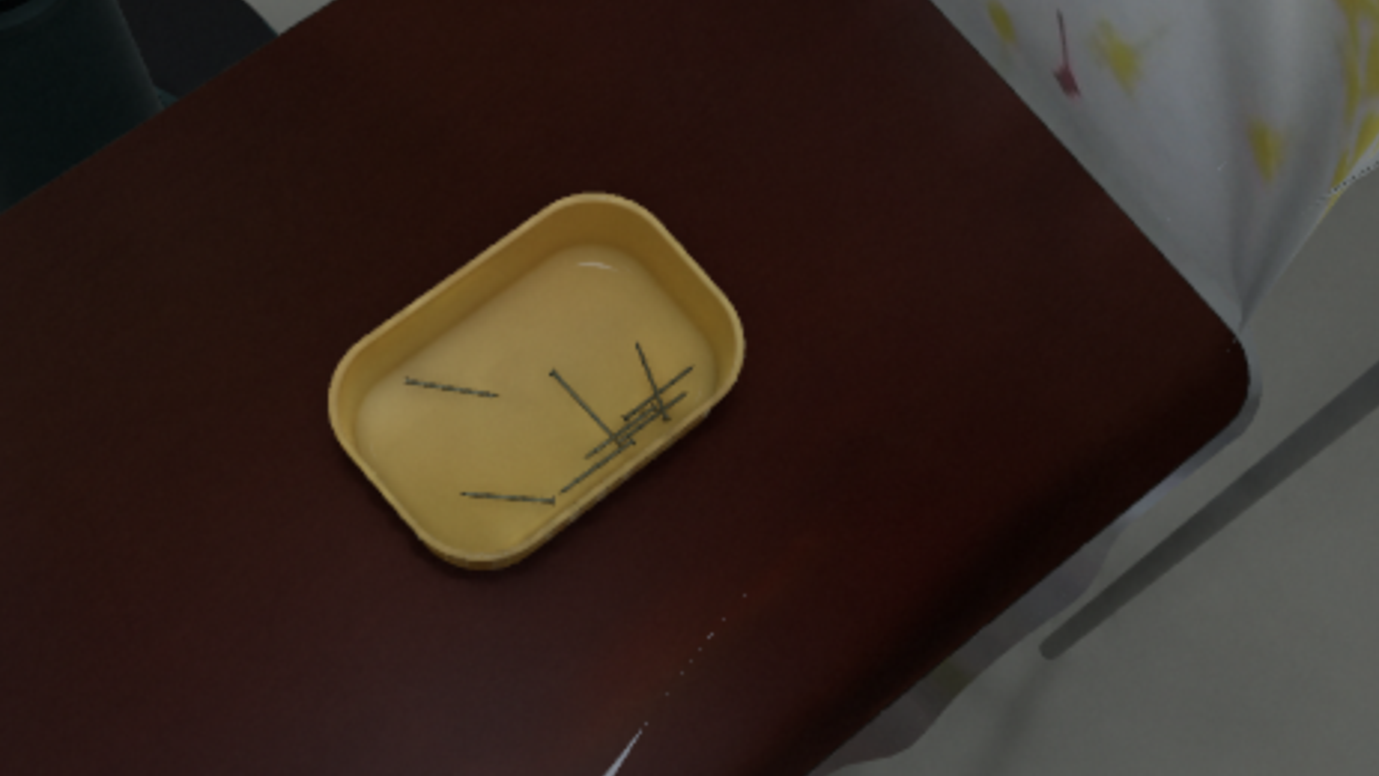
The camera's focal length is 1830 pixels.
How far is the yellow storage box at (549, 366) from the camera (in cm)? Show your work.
True size ≈ 24.5 cm
Opposite edges: (382, 495), (692, 257)
Size in the image = sqrt((692 - 382)^2 + (495 - 257)^2) = 391 px
Distance from the camera = focal length * true size / size in the image = 1830 * 24.5 / 391 = 114.7 cm
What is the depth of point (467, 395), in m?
1.168
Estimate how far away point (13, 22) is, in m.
1.261
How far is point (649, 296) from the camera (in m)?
1.199
